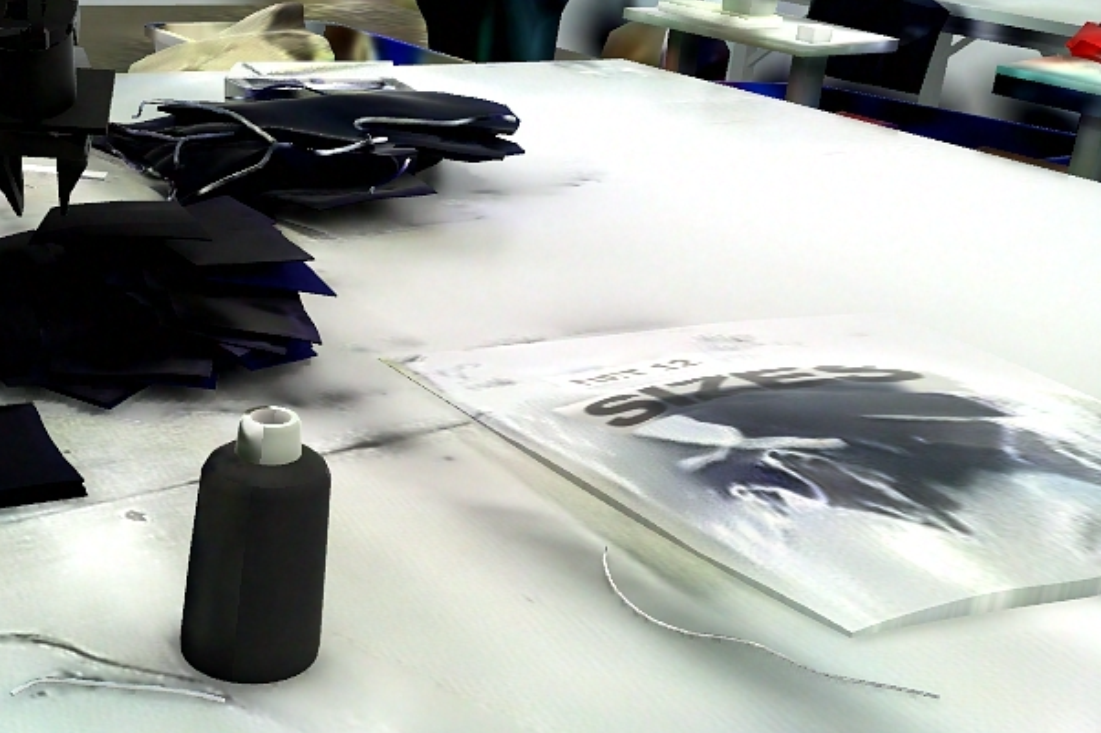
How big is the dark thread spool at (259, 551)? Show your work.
Real size ≈ 11.9 cm
Edge pixels: (245, 683), (276, 405)
Apparent size = √((276 − 245)² + (683 − 405)²) = 280 px
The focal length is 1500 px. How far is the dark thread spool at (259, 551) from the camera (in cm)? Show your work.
Distance from the camera = focal length × real size / apparent size = 1500 × 11.9 / 280 = 63.8 cm
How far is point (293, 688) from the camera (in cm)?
64.1
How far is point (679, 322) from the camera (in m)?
1.163
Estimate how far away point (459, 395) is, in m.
0.973
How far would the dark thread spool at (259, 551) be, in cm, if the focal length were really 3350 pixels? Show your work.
Distance from the camera = focal length × real size / apparent size = 3350 × 11.9 / 280 = 142.4 cm
